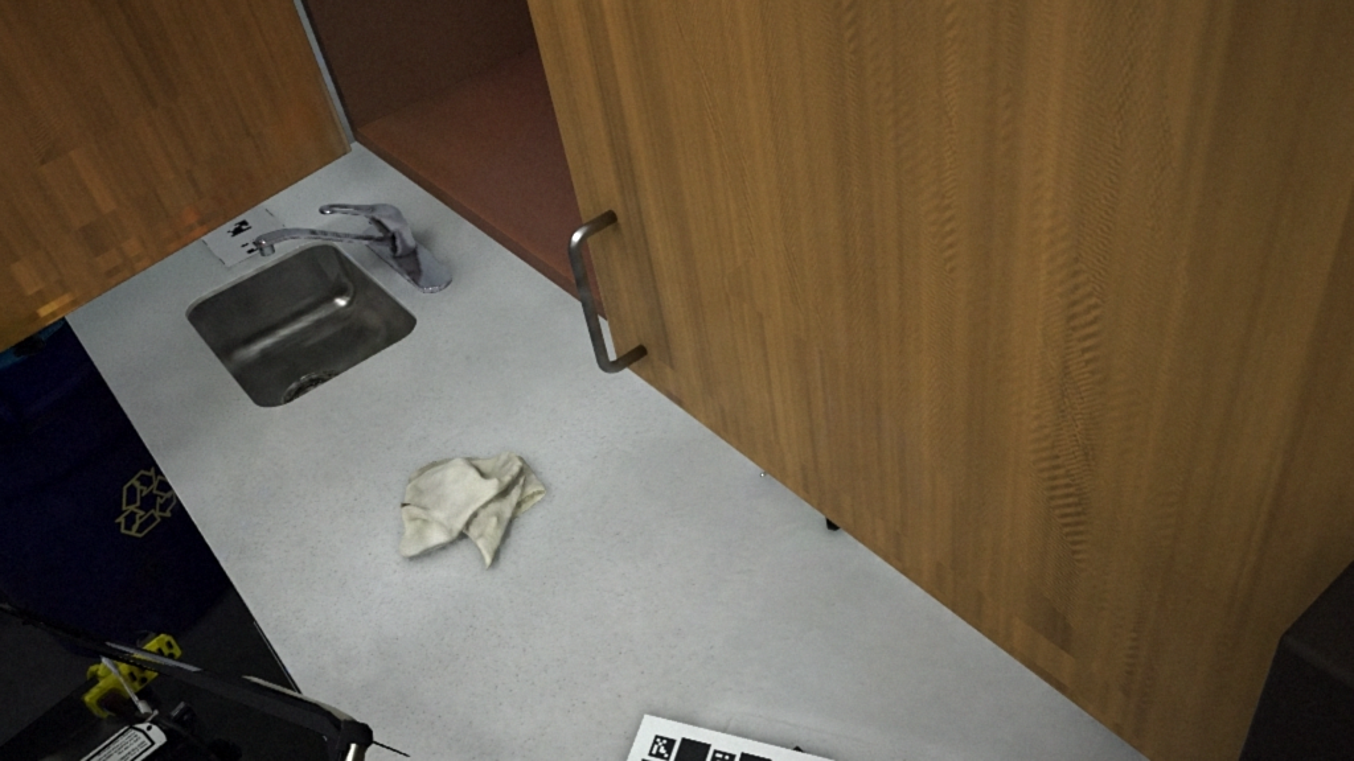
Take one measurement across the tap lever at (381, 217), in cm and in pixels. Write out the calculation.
Actual size ≈ 10.7 cm
Edge pixels: (339, 203), (407, 226)
Apparent size = √((407 − 339)² + (226 − 203)²) = 72 px
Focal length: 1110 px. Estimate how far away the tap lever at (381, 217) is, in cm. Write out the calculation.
Depth = focal length × actual size ÷ apparent size = 1110 × 10.7 ÷ 72 = 165.0 cm
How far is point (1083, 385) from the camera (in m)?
0.402
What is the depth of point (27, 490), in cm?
203.7
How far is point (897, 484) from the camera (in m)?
0.543
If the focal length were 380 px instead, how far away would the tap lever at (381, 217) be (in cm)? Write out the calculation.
Depth = focal length × actual size ÷ apparent size = 380 × 10.7 ÷ 72 = 56.5 cm
